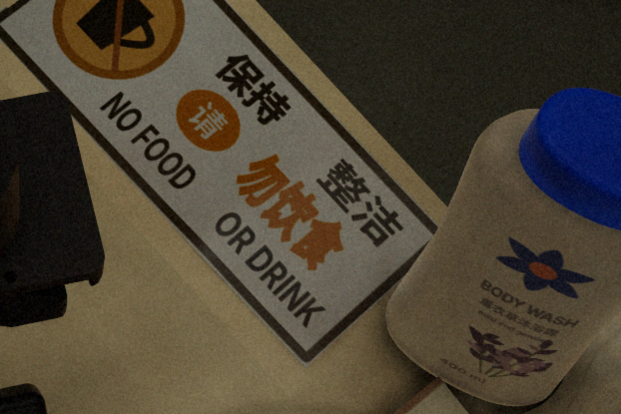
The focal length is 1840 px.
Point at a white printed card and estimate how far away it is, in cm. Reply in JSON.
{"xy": [161, 101], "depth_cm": 78.5}
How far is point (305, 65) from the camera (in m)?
0.792
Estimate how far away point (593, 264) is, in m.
0.597
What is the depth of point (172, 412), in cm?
74.5
